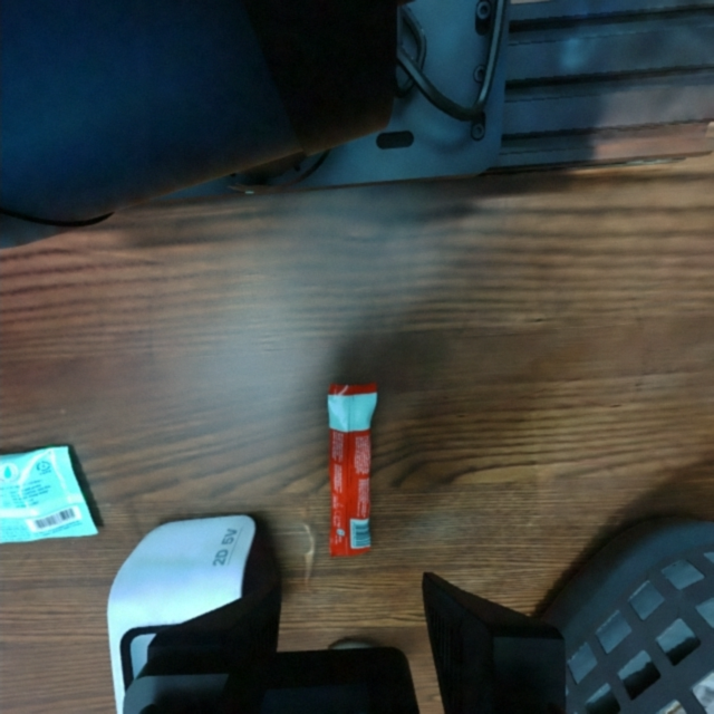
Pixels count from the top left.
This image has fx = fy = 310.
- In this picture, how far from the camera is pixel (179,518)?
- 25 centimeters
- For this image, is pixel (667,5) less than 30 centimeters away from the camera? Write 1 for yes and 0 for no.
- 1
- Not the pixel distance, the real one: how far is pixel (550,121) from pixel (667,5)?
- 6 centimeters
